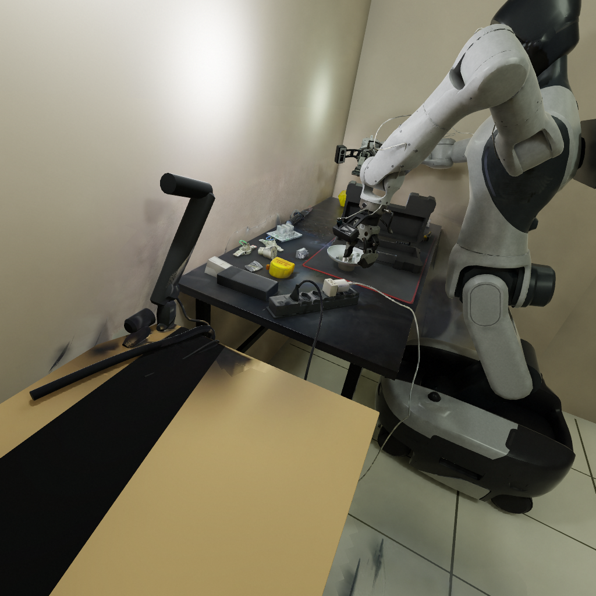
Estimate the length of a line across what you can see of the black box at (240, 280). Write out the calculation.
Real size ~ 16.1 cm
Edge pixels: (218, 272), (275, 293)
Size in the image = sqrt((275 - 218)**2 + (293 - 272)**2) = 61 px
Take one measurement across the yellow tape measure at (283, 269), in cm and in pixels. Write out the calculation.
Real size ~ 7.4 cm
Edge pixels: (269, 264), (292, 273)
Size in the image = sqrt((292 - 269)**2 + (273 - 264)**2) = 25 px
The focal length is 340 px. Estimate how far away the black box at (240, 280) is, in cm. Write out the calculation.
Depth = focal length * real size / size in the image = 340 * 16.1 / 61 = 89.7 cm
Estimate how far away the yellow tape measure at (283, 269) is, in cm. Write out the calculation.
Depth = focal length * real size / size in the image = 340 * 7.4 / 25 = 100.6 cm
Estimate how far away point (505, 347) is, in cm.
120.6
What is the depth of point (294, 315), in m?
0.853
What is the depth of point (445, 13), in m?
1.395
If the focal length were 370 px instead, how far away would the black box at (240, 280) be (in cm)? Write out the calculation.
Depth = focal length * real size / size in the image = 370 * 16.1 / 61 = 97.7 cm
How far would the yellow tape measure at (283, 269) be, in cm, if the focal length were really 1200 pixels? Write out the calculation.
Depth = focal length * real size / size in the image = 1200 * 7.4 / 25 = 355.2 cm
